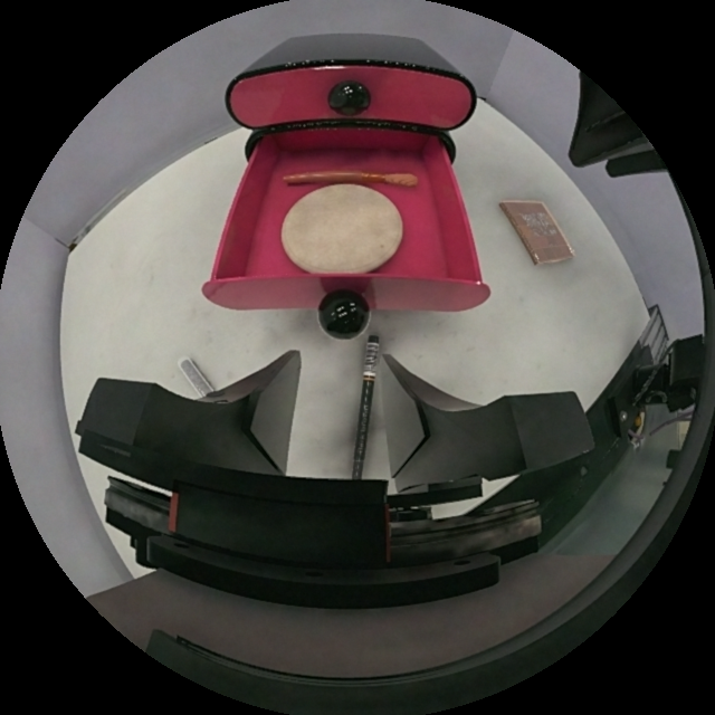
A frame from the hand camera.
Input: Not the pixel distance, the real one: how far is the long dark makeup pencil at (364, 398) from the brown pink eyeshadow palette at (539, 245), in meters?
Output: 0.307
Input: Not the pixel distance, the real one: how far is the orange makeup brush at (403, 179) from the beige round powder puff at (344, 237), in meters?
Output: 0.089
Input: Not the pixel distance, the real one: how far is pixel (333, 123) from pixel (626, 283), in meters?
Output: 0.568
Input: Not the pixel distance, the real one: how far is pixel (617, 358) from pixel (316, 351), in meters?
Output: 0.454
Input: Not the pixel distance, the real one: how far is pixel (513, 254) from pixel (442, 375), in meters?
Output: 0.194
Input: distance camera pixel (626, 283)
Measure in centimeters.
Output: 27.2
